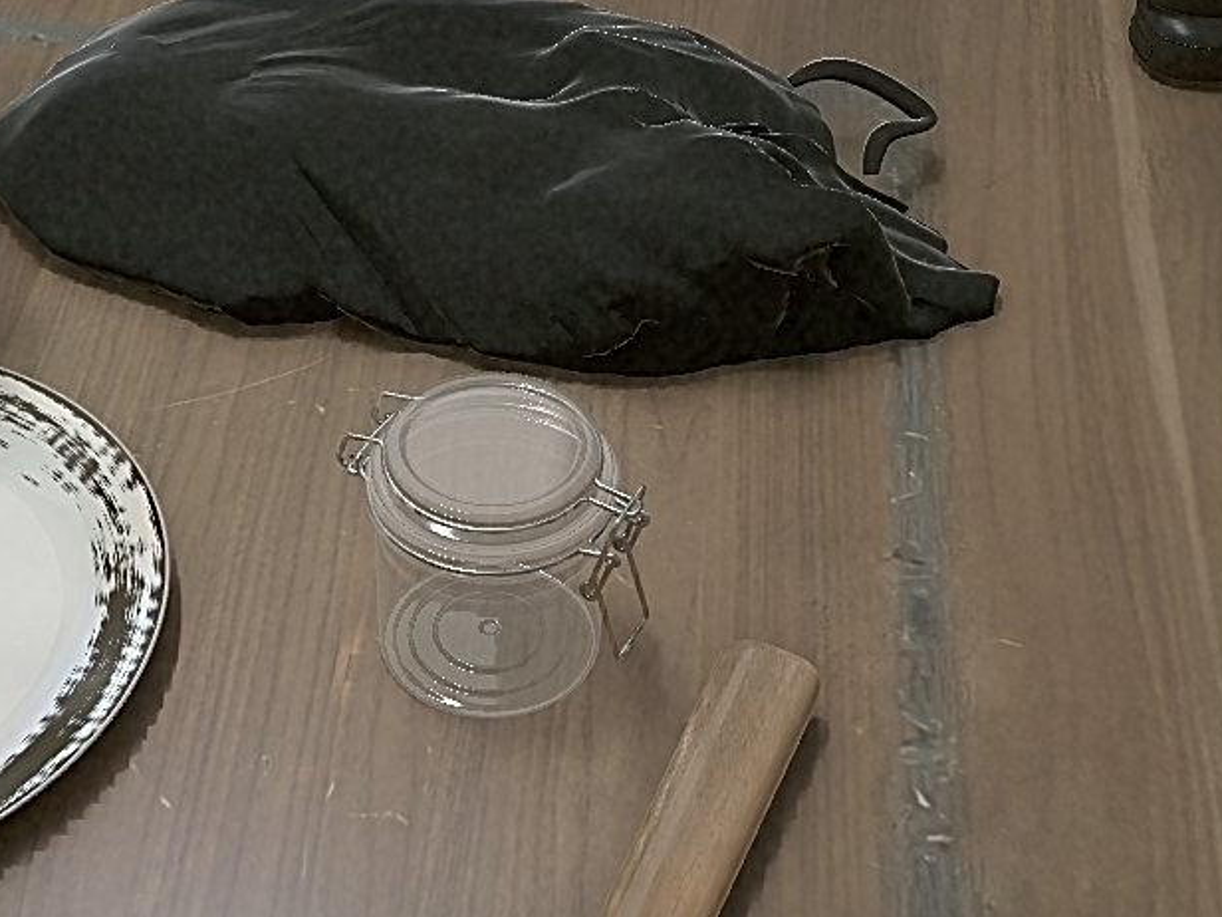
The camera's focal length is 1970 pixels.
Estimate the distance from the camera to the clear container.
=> 610 mm.
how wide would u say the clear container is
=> 89 mm.
